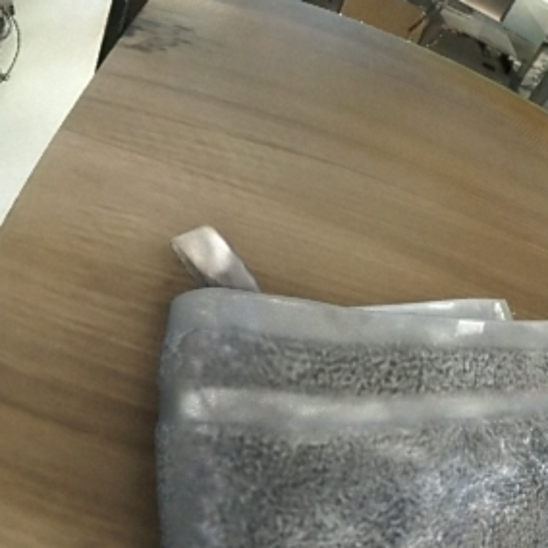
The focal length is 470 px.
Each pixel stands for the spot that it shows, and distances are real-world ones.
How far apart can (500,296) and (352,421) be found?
0.117 meters

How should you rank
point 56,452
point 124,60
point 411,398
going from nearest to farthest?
1. point 56,452
2. point 411,398
3. point 124,60

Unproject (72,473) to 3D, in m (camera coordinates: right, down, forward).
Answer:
(-0.059, 0.061, 0.124)

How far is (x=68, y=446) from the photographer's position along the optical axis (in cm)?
12.8

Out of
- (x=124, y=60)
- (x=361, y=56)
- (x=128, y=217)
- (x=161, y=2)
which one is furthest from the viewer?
(x=361, y=56)

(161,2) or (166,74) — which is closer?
(166,74)

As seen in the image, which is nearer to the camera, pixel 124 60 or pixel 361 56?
pixel 124 60

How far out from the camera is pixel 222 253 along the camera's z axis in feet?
0.498

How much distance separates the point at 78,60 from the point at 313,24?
3.929 ft

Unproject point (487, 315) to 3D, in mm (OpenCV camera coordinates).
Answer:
(98, 18, 202)

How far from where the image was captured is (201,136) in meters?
0.206

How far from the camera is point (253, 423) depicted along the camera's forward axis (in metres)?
0.128

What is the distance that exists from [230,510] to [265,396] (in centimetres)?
3.4

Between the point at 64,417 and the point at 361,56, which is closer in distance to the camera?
the point at 64,417

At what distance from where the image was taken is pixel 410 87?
0.920 ft

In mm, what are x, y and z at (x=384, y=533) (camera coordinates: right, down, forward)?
(35, 73, 120)

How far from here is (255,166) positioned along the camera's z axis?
0.205 m

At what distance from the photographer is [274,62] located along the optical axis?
25.2cm

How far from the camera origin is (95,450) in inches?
5.12

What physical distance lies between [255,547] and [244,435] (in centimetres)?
3.1

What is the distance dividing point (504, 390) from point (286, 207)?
0.116 meters

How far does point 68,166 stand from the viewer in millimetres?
178

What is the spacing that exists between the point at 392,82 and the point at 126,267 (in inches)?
8.24
